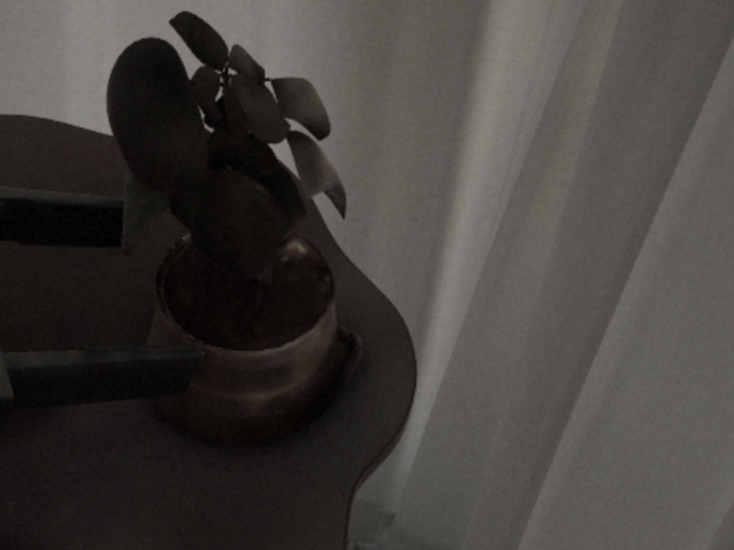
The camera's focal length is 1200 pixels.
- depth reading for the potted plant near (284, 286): 53 centimeters
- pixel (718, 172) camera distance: 49 centimeters
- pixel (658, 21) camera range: 50 centimeters
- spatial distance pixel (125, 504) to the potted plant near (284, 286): 12 centimeters
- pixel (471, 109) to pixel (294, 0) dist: 13 centimeters
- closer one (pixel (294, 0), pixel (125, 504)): pixel (125, 504)
